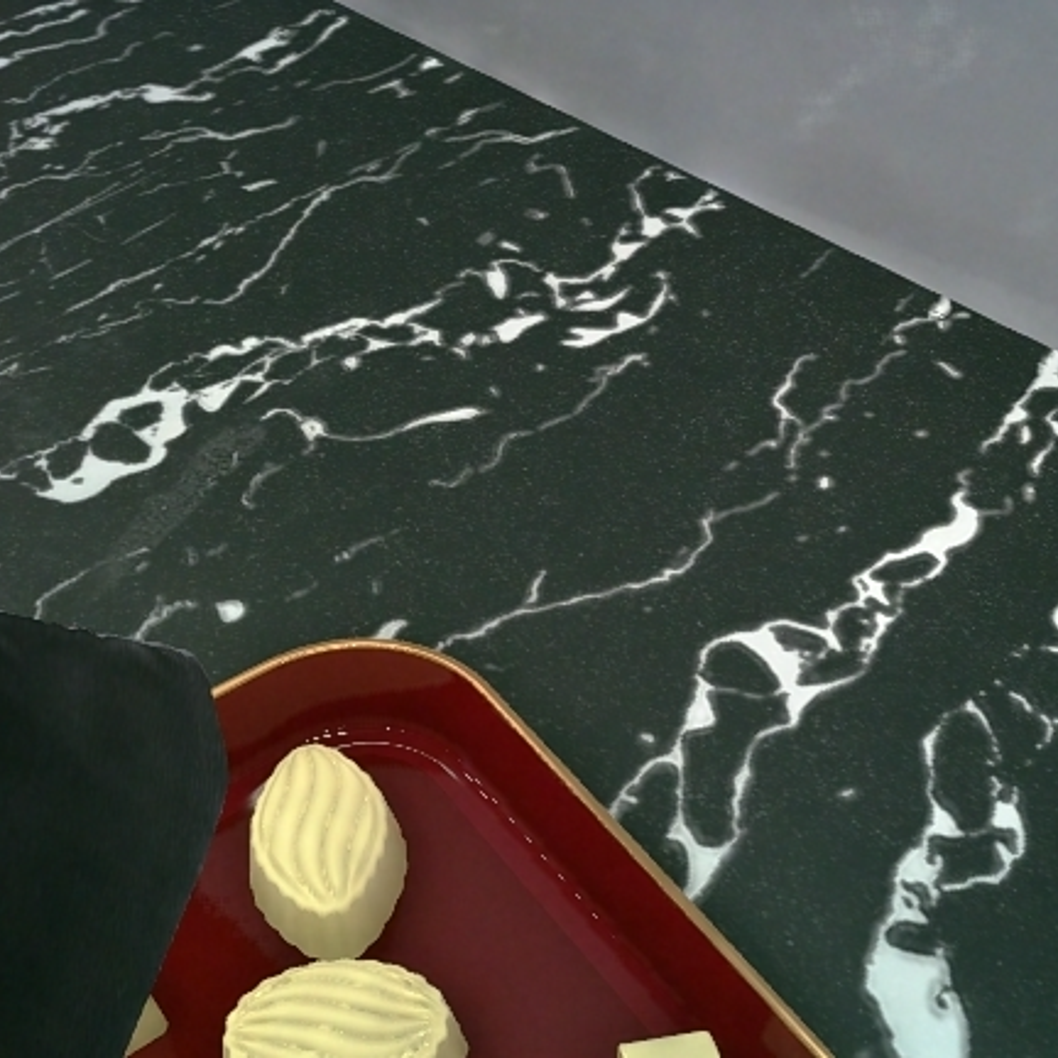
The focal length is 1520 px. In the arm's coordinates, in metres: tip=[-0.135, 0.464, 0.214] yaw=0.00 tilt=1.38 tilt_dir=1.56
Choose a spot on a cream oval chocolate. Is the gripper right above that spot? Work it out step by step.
Cream oval chocolate: at (312, 897)
Spot straight below the gripper: below the picture
Error right in the picture ~ -0.055 m
Error up in the picture ~ 0.068 m
Picture right, in the arm's axes = (cos(yaw), sin(yaw)) = (cos(0.00), sin(0.00)) = (1.000, 0.000)
Picture up, in the arm's axes = (-sin(yaw), cos(yaw)) = (0.000, 1.000)
Move = error right * picture right + error up * picture up = -0.055 * (1.000, 0.000) + 0.068 * (0.000, 1.000) = (-0.055, 0.068) m
Target = tip + move = (-0.135, 0.464) + (-0.055, 0.068) = (-0.190, 0.532) m
Length of the move = sqrt((-0.055)**2 + 0.068**2) = 0.087 m
Lined up (within 0.02 m)? 0.087 >= 0.02, so no
